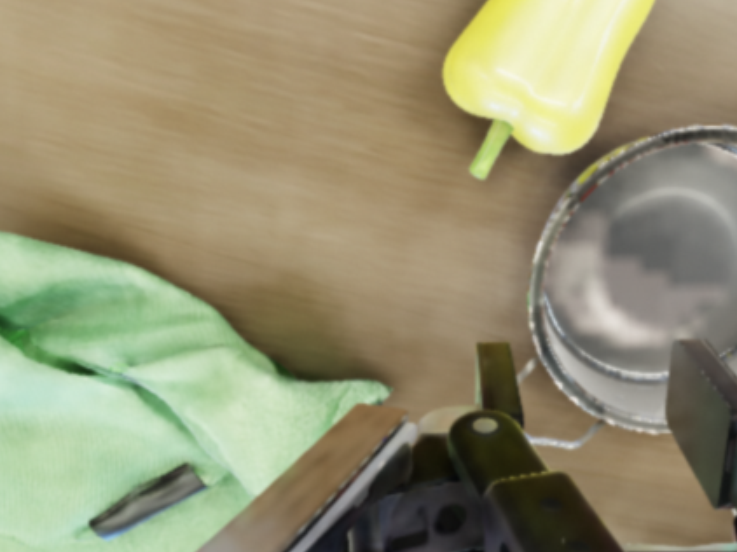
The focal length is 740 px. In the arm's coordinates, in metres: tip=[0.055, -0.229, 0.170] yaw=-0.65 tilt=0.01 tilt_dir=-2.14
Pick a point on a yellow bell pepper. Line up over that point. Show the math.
Yellow bell pepper: pixel (554, 98)
Going straight down, the gripper lands at: (541, 263)
Gap right in the image ≈ -0.003 m
Gap up in the image ≈ 0.057 m
Image right, in the arm's axes = (cos(yaw), sin(yaw)) = (cos(-0.65), sin(-0.65)) = (0.796, -0.605)
Image up, in the arm's axes = (-sin(yaw), cos(yaw)) = (0.605, 0.796)
Move = gap right · image right + gap up · image up = -0.003 · (0.796, -0.605) + 0.057 · (0.605, 0.796) = (0.032, 0.047) m
Target = tip + move = (0.055, -0.229) + (0.032, 0.047) = (0.087, -0.182) m
Distance to move = √(0.032² + 0.047²) = 0.057 m
Already lined up (within 0.02 m)? 0.057 ≥ 0.02, so no
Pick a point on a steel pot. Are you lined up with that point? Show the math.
Steel pot: pixel (657, 240)
Going straight down, the gripper lands at: (541, 263)
Gap right in the image ≈ 0.040 m
Gap up in the image ≈ 0.007 m
Image right, in the arm's axes = (cos(yaw), sin(yaw)) = (cos(-0.65), sin(-0.65)) = (0.796, -0.605)
Image up, in the arm's axes = (-sin(yaw), cos(yaw)) = (0.605, 0.796)
Move = gap right · image right + gap up · image up = 0.040 · (0.796, -0.605) + 0.007 · (0.605, 0.796) = (0.036, -0.019) m
Target = tip + move = (0.055, -0.229) + (0.036, -0.019) = (0.091, -0.248) m
Distance to move = √(0.036² + (-0.019)²) = 0.041 m
Lined up (within 0.02 m)? 0.041 ≥ 0.02, so no
